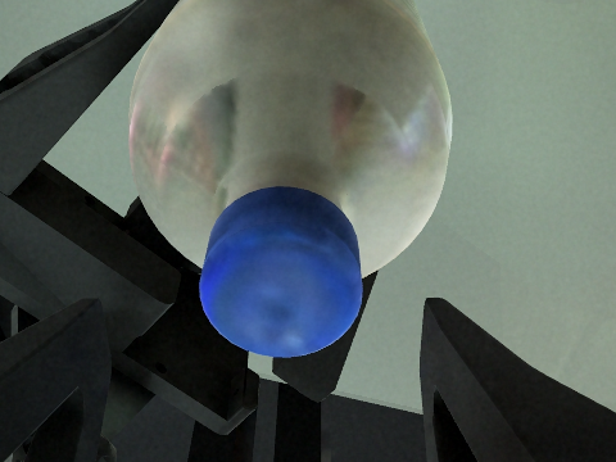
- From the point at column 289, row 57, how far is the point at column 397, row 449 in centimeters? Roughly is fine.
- 105 cm
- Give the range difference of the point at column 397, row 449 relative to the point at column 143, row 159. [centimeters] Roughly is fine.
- 97 cm
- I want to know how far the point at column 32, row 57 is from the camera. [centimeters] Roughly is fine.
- 24 cm
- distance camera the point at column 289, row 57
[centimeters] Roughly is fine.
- 16 cm
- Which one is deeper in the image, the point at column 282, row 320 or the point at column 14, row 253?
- the point at column 14, row 253
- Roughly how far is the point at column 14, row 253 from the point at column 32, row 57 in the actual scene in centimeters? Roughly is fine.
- 6 cm
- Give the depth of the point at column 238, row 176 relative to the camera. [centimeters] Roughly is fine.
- 16 cm
